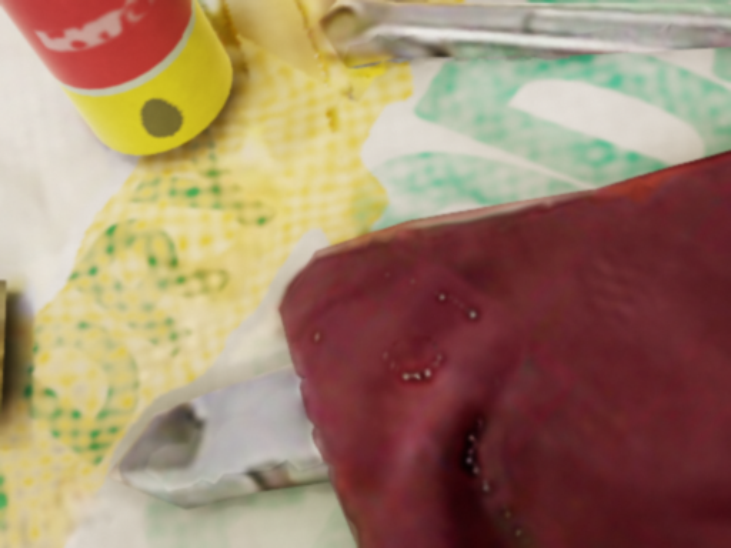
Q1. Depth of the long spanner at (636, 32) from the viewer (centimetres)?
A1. 31.2

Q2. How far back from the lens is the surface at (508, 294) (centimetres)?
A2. 26.7

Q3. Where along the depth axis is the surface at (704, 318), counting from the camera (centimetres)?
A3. 24.4

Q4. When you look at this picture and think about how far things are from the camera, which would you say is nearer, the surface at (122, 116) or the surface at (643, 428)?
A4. surface at (643, 428)

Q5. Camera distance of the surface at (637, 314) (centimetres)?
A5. 25.2

